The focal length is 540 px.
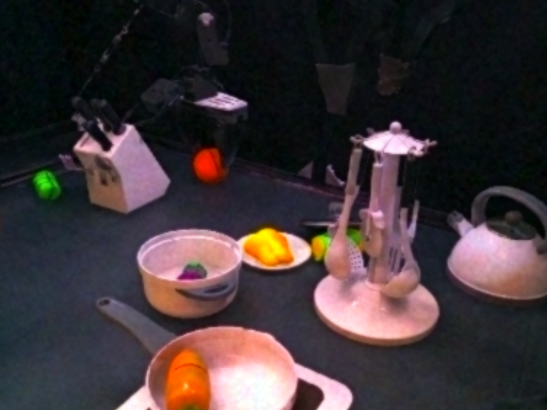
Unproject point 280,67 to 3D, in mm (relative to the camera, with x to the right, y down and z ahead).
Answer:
(10, -222, 883)

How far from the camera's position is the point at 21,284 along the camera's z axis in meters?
0.630

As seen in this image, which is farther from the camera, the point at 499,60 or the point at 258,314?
the point at 499,60

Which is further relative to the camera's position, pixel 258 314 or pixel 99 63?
pixel 99 63

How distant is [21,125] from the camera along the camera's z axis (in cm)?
108.8

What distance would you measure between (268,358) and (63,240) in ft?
1.312

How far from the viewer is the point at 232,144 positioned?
88.2 cm

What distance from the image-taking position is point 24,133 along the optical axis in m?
1.089

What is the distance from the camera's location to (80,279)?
2.109ft

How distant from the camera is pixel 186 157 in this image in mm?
1040

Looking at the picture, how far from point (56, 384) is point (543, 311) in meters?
0.529

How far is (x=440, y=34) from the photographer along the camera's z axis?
2.403 feet

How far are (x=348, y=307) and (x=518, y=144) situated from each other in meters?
0.336

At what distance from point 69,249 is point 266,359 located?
0.372m

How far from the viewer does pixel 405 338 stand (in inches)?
21.72

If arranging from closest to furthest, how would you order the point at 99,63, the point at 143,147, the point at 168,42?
the point at 143,147 < the point at 168,42 < the point at 99,63

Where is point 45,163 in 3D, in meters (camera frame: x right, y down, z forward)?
(-0.399, -0.072, 0.940)
